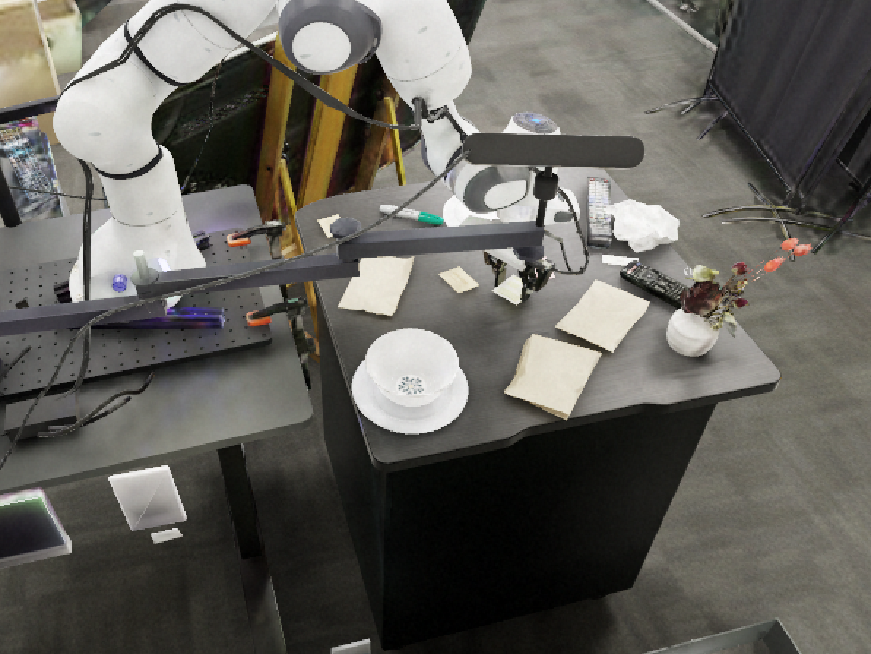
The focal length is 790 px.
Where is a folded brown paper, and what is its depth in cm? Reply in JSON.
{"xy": [551, 372], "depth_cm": 128.7}
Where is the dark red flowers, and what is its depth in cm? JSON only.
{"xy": [699, 296], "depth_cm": 127.1}
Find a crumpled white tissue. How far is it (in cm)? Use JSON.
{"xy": [629, 220], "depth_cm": 153.3}
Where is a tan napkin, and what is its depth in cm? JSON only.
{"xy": [604, 302], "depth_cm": 142.4}
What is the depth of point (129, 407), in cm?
121.1
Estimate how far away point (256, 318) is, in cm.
129.4
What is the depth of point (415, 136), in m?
2.81
